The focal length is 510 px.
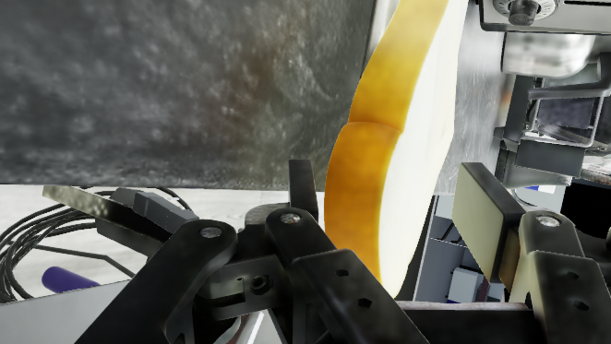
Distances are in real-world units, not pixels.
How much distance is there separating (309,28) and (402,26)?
4.2cm

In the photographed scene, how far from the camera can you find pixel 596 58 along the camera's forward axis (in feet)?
2.65

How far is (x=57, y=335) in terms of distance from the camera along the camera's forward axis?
263mm

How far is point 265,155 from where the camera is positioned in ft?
0.57

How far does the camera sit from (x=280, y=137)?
0.18 metres

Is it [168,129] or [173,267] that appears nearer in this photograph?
[173,267]

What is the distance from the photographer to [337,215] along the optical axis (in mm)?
175

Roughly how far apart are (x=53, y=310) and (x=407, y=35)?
0.711 feet

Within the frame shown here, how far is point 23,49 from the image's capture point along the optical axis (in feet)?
0.29

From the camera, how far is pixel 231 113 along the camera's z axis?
151 mm

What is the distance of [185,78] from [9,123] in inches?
1.91

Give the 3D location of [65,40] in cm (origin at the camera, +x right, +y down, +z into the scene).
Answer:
(-4.5, -2.5, 9.4)

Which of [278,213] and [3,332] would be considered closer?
[278,213]

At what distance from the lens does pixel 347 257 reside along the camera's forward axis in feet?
0.33

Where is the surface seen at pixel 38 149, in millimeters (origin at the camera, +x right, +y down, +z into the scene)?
(-50, -4, 94)

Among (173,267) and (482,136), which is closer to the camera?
(173,267)

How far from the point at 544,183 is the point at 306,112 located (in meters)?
1.21

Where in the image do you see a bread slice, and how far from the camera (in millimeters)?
[410,89], 180 millimeters
